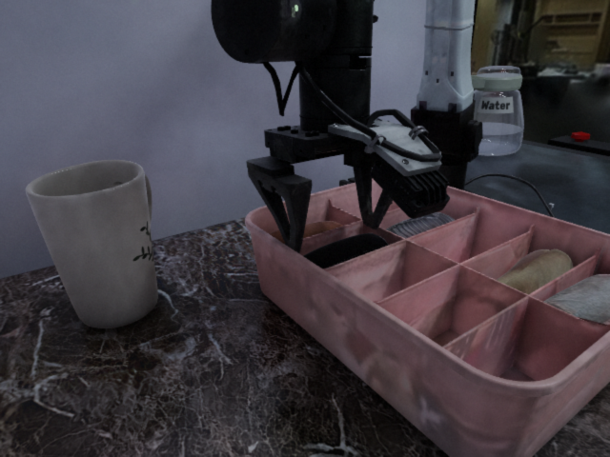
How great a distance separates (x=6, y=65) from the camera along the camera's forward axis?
1.598 ft

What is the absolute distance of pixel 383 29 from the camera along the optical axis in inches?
28.40

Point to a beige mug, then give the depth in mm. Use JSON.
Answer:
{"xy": [96, 267], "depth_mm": 360}

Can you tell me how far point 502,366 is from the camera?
1.072ft

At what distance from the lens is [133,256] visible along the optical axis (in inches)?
14.87

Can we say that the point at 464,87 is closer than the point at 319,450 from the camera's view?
No

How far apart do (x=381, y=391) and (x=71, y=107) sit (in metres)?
0.496

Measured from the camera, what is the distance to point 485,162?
2.820 feet

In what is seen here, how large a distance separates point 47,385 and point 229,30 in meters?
0.300

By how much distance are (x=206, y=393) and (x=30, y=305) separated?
0.241m

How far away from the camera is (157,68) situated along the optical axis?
22.33 inches

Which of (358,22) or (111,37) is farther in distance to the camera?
(111,37)

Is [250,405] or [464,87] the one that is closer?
[250,405]

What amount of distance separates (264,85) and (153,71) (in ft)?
0.531

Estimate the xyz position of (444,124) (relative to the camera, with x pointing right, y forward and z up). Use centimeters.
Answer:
(18.1, 55.1, 13.5)

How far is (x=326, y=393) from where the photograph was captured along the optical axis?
1.053 feet

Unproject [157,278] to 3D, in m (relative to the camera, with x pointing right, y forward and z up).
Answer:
(-0.166, 0.480, -0.057)

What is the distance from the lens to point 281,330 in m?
0.390
